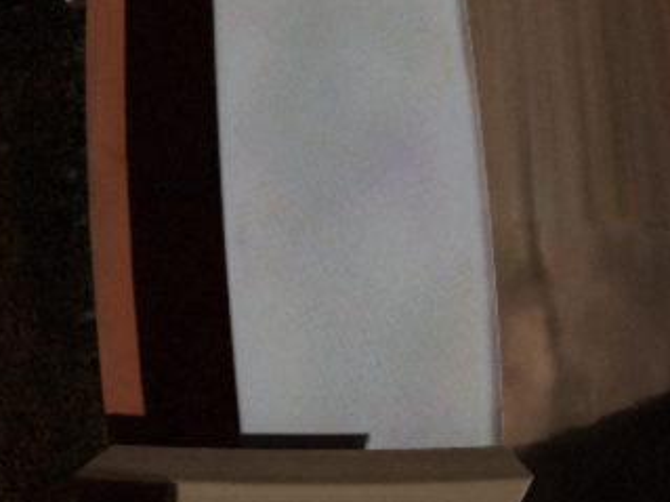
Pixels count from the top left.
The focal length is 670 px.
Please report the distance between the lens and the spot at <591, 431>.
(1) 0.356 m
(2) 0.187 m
2
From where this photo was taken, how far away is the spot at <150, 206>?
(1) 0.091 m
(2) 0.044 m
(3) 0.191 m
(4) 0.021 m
3
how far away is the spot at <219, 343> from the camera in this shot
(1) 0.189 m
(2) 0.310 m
1
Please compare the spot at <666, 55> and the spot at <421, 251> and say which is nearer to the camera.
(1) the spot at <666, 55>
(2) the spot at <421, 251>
2
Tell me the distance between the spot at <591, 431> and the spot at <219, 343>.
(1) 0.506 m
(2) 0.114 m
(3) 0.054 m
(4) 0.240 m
2
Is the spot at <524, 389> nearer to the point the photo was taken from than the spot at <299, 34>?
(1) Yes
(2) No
2
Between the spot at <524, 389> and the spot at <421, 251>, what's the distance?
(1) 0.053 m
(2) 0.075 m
2
